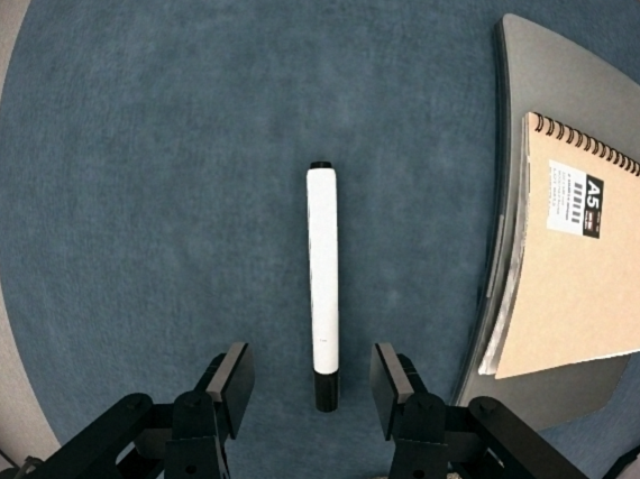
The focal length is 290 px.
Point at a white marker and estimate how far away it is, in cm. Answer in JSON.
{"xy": [329, 284], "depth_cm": 14.6}
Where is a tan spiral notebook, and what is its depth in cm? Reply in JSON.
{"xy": [547, 319], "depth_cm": 13.1}
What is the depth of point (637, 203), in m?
0.115
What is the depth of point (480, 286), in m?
0.159
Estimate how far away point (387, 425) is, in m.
0.084
